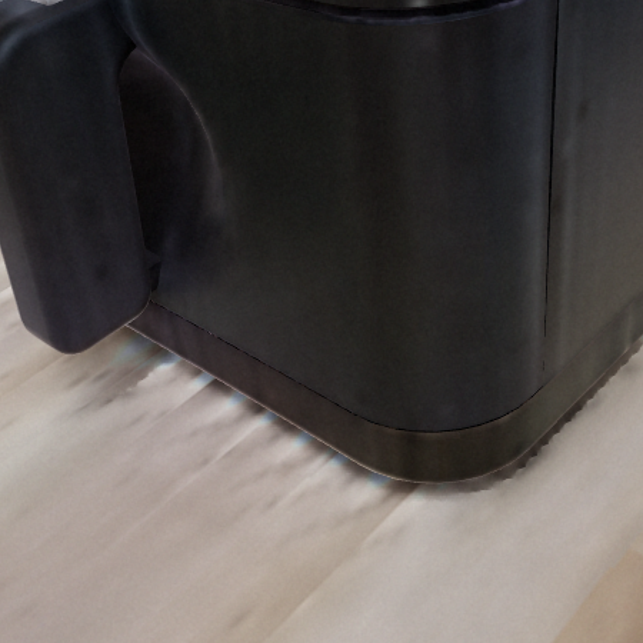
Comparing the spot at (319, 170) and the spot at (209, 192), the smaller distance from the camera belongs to the spot at (319, 170).
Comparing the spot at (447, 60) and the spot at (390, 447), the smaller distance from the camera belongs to the spot at (447, 60).
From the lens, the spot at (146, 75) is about 35.1 centimeters away.
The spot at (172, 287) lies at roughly 36.3 centimeters from the camera.
